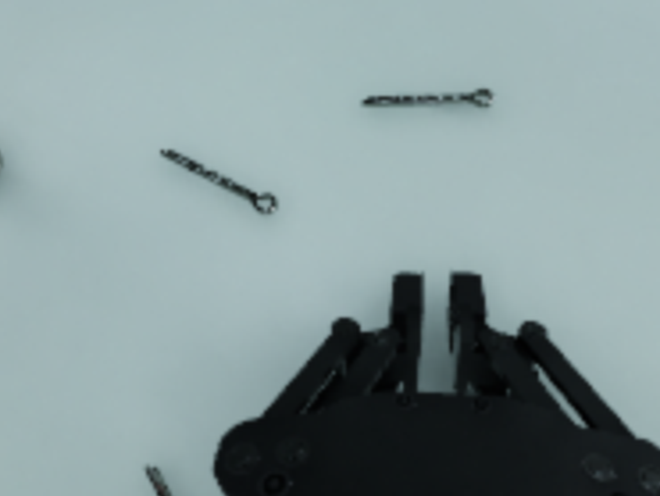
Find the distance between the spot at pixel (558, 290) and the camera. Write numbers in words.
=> Seven inches.
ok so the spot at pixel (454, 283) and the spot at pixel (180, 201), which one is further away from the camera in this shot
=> The spot at pixel (180, 201).
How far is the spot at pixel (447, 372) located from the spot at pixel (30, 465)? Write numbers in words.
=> Five inches.
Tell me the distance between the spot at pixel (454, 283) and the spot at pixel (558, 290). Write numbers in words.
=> Two inches.
